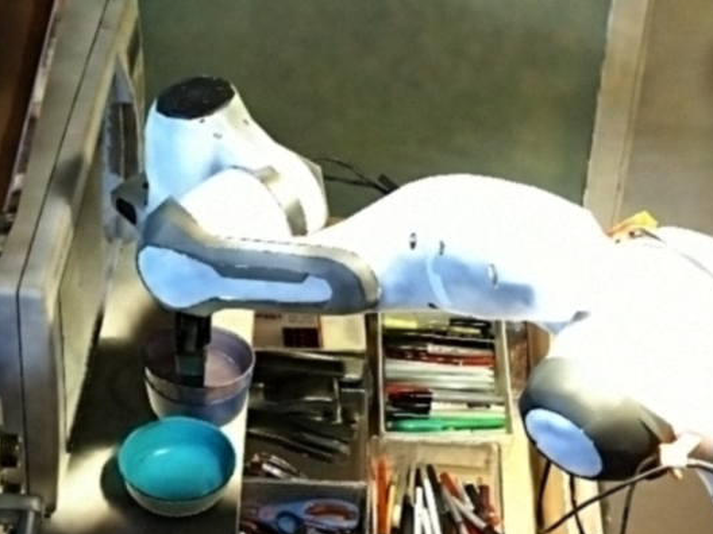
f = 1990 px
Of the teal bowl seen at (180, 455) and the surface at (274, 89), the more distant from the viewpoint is the surface at (274, 89).
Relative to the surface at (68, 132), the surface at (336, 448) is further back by 0.4 metres.
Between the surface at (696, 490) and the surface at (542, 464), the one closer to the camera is the surface at (542, 464).
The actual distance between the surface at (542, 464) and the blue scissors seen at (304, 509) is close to 0.3 metres.
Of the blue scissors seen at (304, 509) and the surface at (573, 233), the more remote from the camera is the blue scissors seen at (304, 509).
